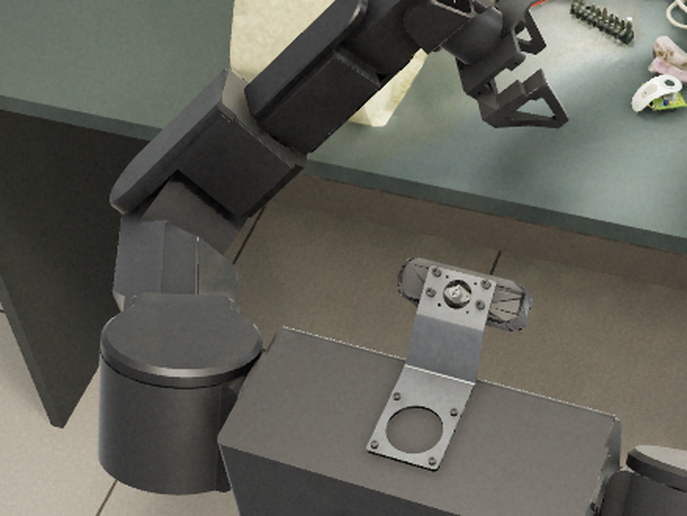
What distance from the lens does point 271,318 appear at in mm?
2576

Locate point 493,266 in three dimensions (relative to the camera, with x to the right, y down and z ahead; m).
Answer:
(0.234, 0.013, 2.595)

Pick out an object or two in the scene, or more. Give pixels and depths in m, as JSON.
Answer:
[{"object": "pale pink rag", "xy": [670, 53], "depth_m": 1.774}, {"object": "black screwdriver bit strip", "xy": [592, 11], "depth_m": 1.836}]

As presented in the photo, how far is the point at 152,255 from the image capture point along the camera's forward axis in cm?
141.8

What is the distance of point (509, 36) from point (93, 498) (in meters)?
1.18

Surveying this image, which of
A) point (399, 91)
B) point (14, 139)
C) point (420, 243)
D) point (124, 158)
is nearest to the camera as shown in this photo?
point (399, 91)

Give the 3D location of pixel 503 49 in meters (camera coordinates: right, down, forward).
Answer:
(0.142, -0.186, 1.481)

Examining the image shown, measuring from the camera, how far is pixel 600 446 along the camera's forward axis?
44.48 inches

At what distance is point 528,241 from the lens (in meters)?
2.57

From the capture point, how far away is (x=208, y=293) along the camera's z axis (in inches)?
52.89

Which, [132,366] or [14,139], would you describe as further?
[14,139]

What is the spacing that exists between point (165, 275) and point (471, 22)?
0.36 metres

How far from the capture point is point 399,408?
1.16 meters

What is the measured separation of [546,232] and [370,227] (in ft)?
0.99

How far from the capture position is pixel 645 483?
43.53 inches

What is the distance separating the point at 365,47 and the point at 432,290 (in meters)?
0.36

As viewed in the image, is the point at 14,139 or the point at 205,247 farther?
the point at 14,139

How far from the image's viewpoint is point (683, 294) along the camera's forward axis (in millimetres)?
2520
